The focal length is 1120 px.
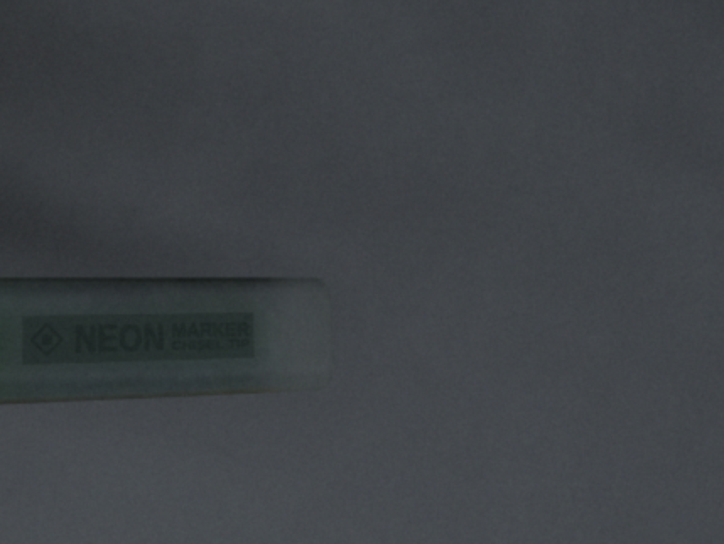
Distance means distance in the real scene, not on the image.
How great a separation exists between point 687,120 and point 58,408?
0.28 metres

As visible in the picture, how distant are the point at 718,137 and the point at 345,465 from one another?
21.4cm

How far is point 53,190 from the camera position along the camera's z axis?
0.34 m

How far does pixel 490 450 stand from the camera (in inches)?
16.09

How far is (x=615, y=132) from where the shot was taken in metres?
0.45

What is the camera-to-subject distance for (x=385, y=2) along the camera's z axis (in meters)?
0.40

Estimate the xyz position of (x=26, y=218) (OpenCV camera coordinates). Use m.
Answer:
(-0.102, -0.016, 0.335)

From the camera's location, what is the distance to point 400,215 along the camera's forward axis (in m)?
0.40

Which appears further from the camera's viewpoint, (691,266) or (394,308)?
(691,266)

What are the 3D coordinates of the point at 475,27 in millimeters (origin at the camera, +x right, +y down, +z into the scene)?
(42, -91, 416)

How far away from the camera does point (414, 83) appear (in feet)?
1.32

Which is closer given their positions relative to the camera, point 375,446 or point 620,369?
point 375,446

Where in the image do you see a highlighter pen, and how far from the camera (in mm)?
(145, 316), 213 mm

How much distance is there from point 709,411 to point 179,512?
0.737 feet

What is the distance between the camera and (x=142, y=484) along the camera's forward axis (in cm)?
34.7

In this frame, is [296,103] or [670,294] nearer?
[296,103]

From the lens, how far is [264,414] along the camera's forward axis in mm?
368

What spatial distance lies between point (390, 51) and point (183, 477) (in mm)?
165
